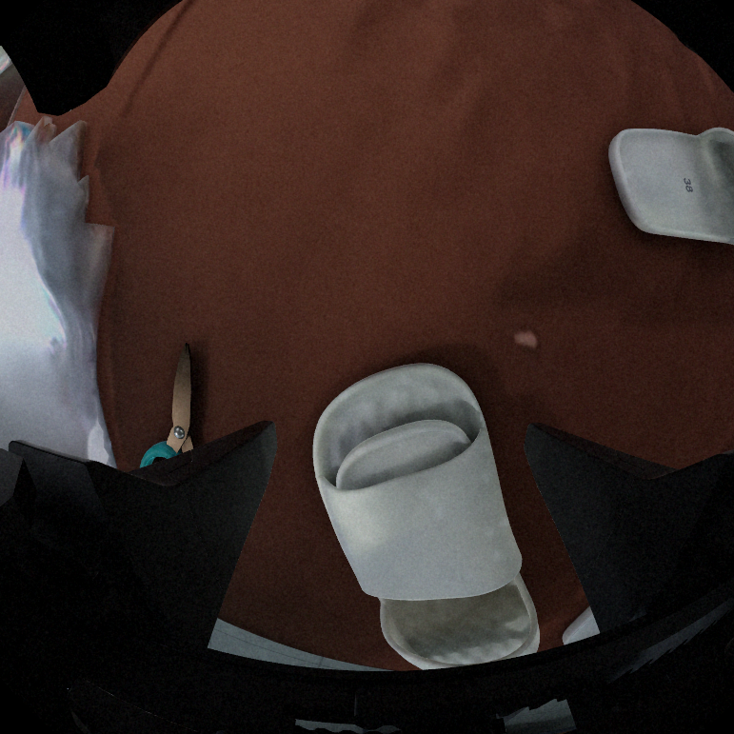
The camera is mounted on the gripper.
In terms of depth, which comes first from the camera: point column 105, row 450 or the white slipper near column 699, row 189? Comparing point column 105, row 450 and the white slipper near column 699, row 189, the smaller distance from the camera belongs to the white slipper near column 699, row 189.
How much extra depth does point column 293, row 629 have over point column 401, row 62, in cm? The depth of point column 293, row 629 exceeds that of point column 401, row 62 by 8.0 cm.
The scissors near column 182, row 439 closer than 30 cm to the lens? yes
